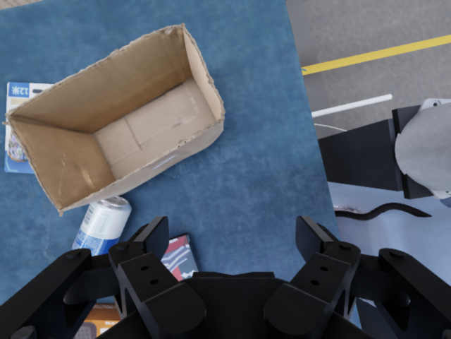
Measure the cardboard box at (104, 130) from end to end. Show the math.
Real size: about 24.3 cm
Opposite edges: (33, 170), (208, 72)
Size in the image = sqrt((208 - 33)^2 + (170 - 72)^2) = 201 px
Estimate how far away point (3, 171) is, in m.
0.393
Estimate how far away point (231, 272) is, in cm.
40.2
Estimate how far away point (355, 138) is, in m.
0.507
